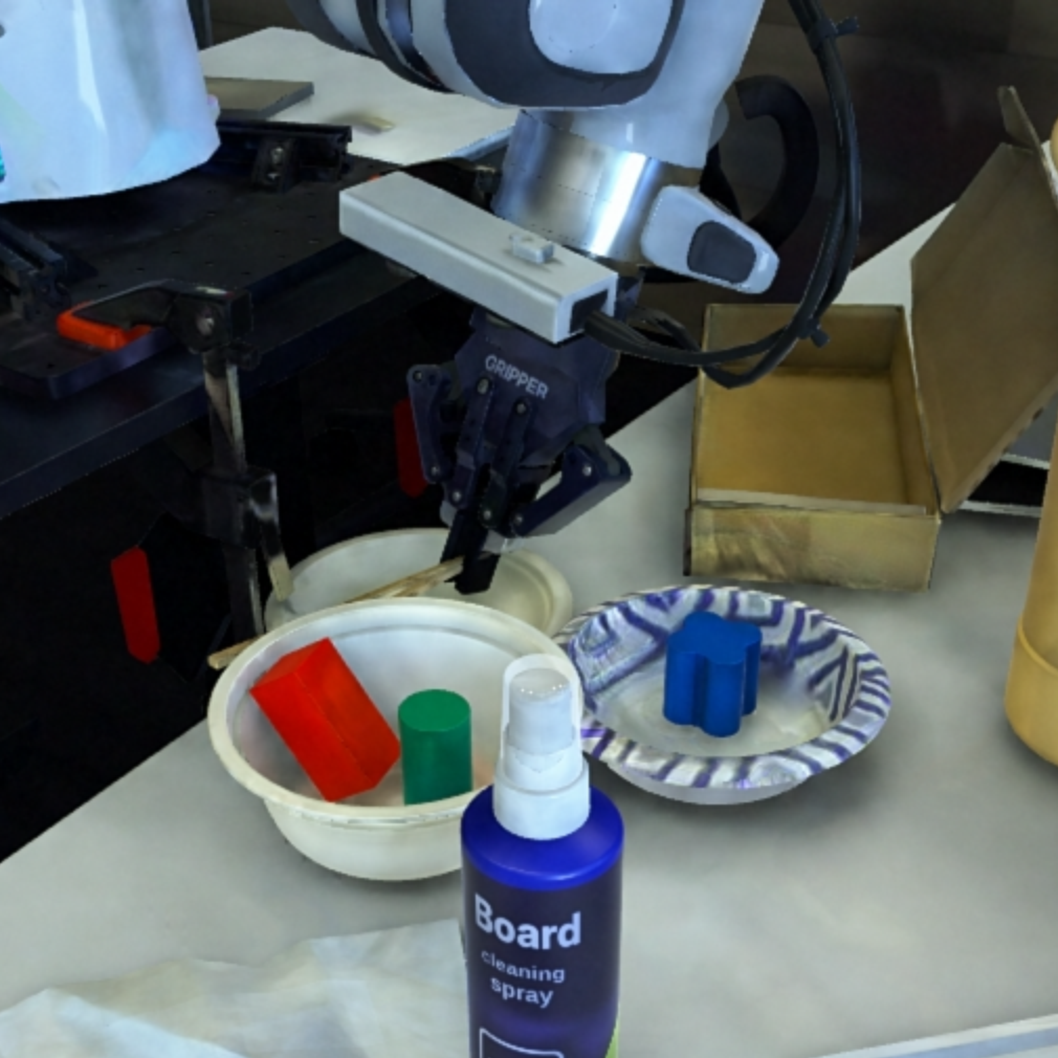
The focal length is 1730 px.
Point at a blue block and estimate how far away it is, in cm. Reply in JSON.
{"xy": [694, 663], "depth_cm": 75.9}
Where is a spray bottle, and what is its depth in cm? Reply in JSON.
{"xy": [560, 952], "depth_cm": 51.2}
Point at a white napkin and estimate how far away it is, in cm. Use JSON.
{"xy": [229, 1044], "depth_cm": 60.8}
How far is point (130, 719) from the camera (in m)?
2.102
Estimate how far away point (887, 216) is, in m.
2.610
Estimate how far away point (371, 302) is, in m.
0.852
